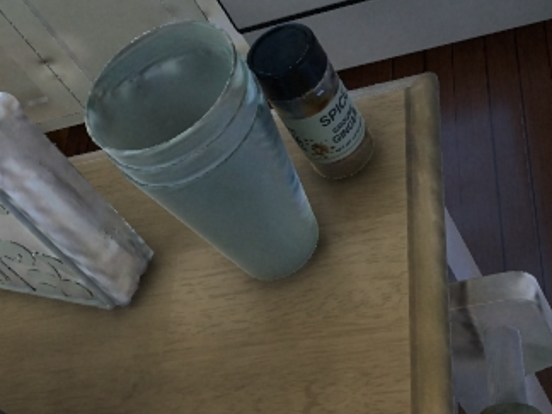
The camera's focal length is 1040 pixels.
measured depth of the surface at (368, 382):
58 centimetres.
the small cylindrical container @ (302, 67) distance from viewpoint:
59 centimetres.
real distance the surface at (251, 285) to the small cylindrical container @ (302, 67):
14 centimetres.
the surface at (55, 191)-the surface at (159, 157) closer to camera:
The surface at (159, 157).
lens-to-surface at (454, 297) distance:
66 centimetres.
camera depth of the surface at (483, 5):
180 centimetres.
